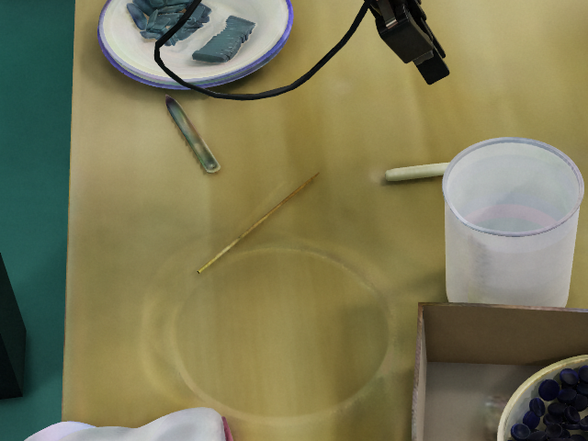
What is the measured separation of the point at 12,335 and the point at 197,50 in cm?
76.1

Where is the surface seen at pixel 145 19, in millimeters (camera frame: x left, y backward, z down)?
(163, -1545, -221)

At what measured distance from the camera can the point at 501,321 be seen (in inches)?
45.12

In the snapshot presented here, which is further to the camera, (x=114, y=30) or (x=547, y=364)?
(x=114, y=30)

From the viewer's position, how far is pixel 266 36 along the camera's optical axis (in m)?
1.501

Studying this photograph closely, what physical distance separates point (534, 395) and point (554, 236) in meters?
0.134

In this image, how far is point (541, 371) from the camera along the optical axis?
1.138 m

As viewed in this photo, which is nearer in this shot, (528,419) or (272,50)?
(528,419)

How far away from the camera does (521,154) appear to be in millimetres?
1195

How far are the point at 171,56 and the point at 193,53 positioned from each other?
2.8cm

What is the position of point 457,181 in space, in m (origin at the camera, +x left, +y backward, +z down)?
(-0.139, -1.191, -0.033)

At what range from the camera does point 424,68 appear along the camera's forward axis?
119.1cm

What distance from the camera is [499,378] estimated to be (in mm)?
1170

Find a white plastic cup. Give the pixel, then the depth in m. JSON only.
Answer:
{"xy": [535, 220], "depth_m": 1.241}

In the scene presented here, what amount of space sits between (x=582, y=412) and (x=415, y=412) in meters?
0.156

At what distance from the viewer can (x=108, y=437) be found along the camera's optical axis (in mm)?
1140

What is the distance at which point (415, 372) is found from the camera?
43.24 inches
